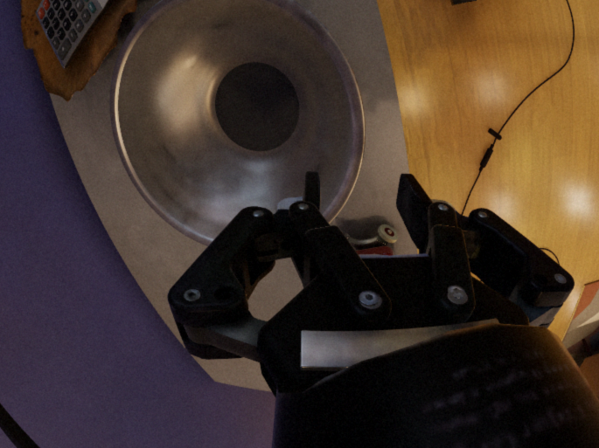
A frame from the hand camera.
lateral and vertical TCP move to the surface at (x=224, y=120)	left 105 mm, up 12 mm
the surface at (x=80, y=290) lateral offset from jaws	left 367 mm
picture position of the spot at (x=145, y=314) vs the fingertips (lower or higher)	lower
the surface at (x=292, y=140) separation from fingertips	106 mm
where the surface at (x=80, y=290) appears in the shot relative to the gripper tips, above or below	below
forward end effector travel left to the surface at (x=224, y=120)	112 mm
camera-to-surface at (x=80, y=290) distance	338 mm
